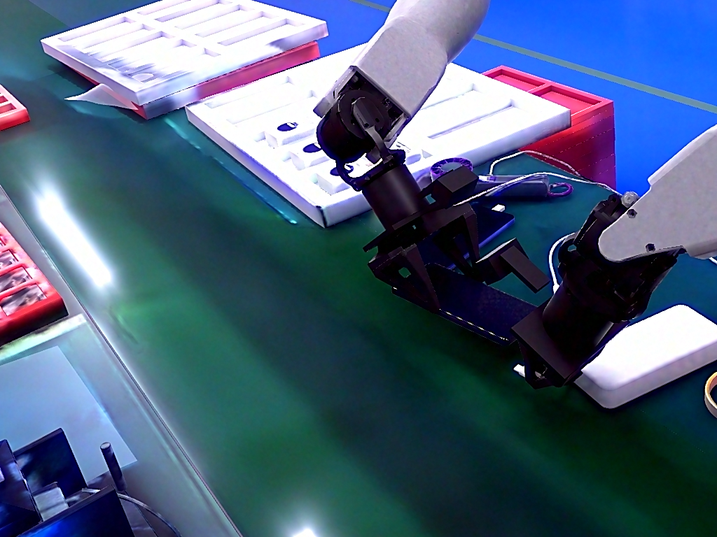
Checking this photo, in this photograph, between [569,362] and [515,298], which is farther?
[515,298]

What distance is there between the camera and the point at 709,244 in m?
0.702

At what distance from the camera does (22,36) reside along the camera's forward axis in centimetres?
252.6

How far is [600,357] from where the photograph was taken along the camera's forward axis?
93.9 cm

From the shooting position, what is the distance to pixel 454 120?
1.497 meters

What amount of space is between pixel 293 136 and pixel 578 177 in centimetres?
46.4

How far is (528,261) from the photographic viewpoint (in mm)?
880

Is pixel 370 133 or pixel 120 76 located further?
pixel 120 76

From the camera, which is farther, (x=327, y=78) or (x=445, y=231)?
(x=327, y=78)

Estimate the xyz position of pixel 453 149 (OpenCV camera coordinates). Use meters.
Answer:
(0.140, -0.176, 1.401)

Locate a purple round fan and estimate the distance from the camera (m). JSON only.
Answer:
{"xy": [522, 190], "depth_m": 1.288}

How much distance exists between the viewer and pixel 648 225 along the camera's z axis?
28.34 inches

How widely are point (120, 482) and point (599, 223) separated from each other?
1.671ft

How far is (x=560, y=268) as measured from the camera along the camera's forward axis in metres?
0.816

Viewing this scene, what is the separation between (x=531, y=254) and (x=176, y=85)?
915mm

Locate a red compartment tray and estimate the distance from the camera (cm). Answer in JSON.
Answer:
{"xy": [45, 310], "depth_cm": 121.6}

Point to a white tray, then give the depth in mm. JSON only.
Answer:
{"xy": [164, 30], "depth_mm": 2101}

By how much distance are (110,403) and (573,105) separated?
1.429 metres

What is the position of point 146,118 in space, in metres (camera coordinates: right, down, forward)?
(-0.405, -0.287, 1.812)

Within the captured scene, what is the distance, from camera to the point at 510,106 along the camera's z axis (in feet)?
5.054
